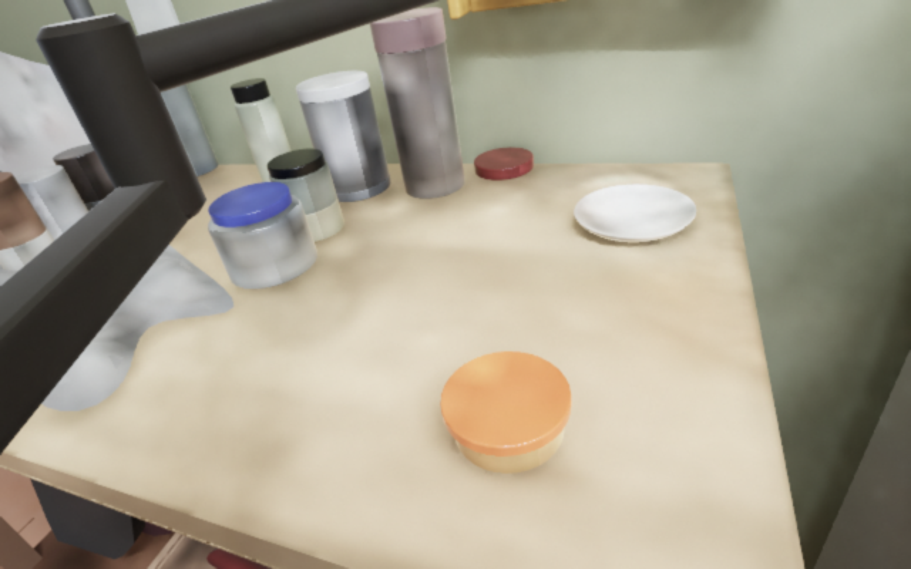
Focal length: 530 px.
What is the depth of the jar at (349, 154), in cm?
61.2
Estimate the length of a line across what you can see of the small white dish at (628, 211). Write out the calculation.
Real size ≈ 11.0 cm
Edge pixels: (574, 213), (696, 213)
Apparent size = 696 - 574 = 122 px
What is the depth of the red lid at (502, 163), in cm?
65.6
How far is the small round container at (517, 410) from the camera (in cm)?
30.0
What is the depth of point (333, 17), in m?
0.258
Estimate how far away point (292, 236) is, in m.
0.503
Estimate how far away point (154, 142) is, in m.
0.211
